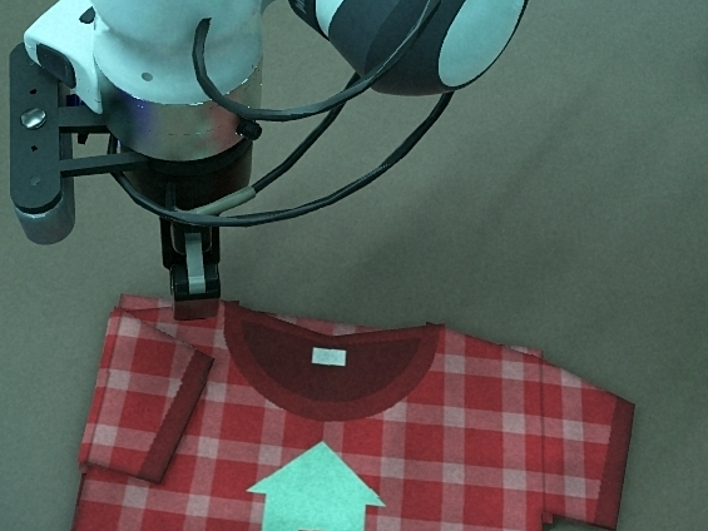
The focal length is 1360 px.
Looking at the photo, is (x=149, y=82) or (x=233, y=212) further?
(x=233, y=212)

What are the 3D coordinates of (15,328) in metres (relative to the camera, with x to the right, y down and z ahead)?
(-0.226, 0.042, 0.910)

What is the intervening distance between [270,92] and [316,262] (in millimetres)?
158

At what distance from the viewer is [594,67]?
1099 millimetres

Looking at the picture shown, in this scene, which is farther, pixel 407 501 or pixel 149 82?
pixel 407 501

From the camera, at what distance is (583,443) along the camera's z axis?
0.90 metres

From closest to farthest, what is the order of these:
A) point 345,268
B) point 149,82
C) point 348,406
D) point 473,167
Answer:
point 149,82 → point 348,406 → point 345,268 → point 473,167

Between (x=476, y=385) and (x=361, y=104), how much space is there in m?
0.26

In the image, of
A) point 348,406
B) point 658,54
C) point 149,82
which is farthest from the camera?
point 658,54

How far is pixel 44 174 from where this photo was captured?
719 millimetres

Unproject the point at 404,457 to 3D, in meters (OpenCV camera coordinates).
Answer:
(0.032, 0.124, 0.880)

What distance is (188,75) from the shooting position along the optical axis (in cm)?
66.8

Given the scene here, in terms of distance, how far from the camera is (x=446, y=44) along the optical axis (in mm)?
631

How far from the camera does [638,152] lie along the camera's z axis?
1.05m

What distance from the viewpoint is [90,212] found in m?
0.97

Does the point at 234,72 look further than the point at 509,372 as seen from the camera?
No

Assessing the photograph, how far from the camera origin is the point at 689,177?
104.7cm

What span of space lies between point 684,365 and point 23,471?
455 millimetres

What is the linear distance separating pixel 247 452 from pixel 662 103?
0.46m

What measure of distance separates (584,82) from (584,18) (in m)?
0.07

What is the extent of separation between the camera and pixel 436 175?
1.02m

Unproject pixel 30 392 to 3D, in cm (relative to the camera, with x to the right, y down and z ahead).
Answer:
(-21.0, 8.3, 88.6)

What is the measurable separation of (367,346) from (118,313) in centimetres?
16.9
